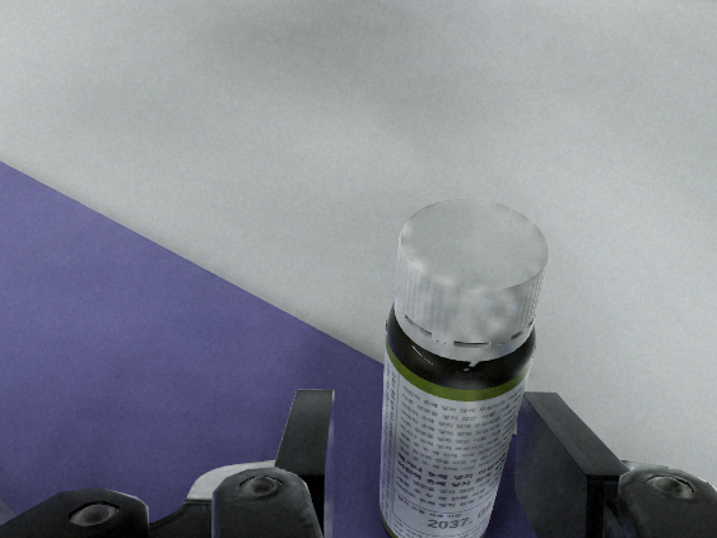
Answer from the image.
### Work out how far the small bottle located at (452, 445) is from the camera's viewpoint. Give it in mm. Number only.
101

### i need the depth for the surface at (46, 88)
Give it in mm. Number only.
308

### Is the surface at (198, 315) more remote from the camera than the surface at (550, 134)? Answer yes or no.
no

